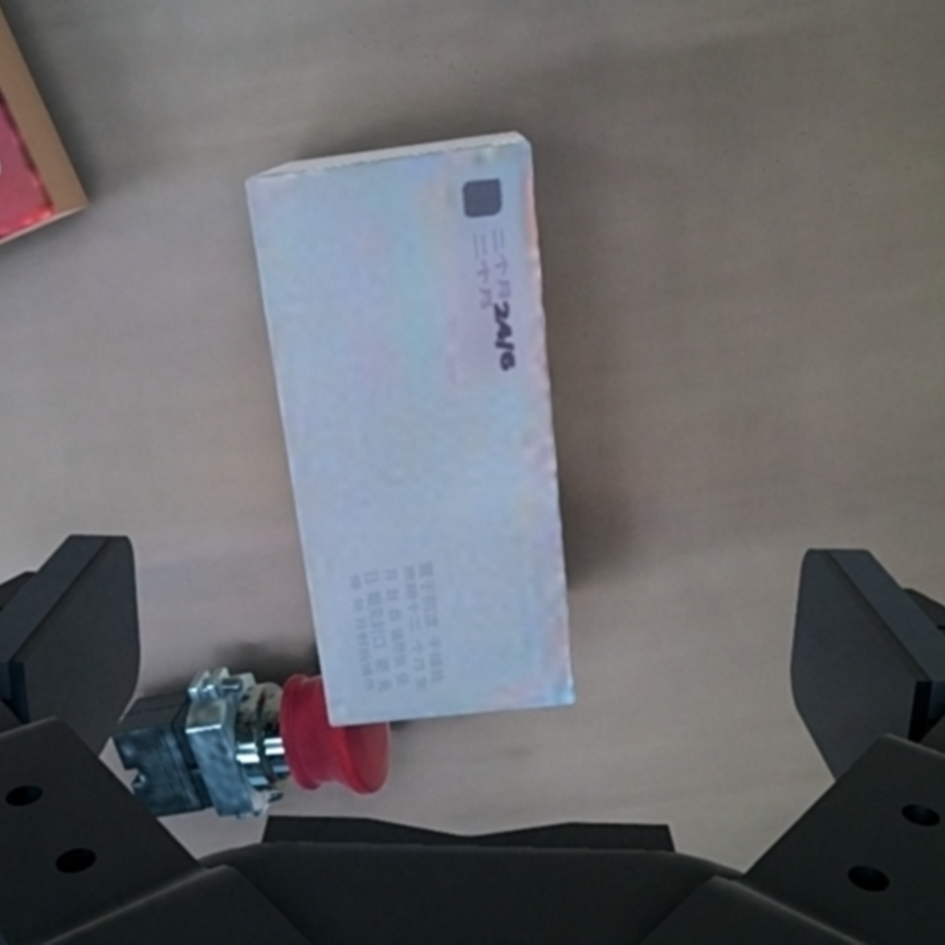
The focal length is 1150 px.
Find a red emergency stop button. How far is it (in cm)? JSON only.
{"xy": [174, 745], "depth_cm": 31.2}
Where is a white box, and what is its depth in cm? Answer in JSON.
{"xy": [389, 471], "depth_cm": 24.9}
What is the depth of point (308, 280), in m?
0.238
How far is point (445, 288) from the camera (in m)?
0.238
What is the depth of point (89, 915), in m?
0.068
